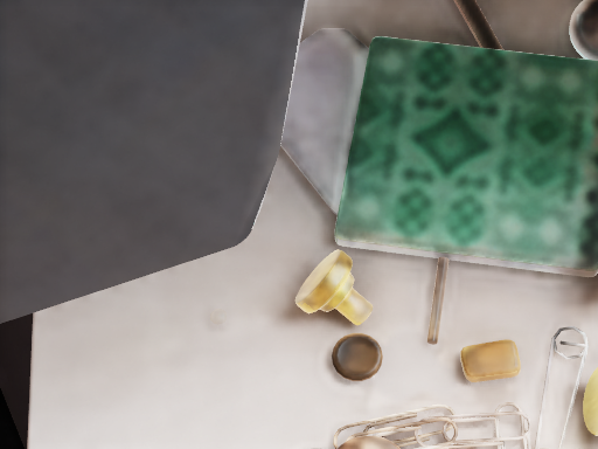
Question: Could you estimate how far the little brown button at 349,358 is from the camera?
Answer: 56.8 centimetres

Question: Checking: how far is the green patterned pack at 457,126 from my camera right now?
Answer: 58.7 centimetres

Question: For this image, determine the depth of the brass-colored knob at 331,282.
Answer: 56.1 centimetres

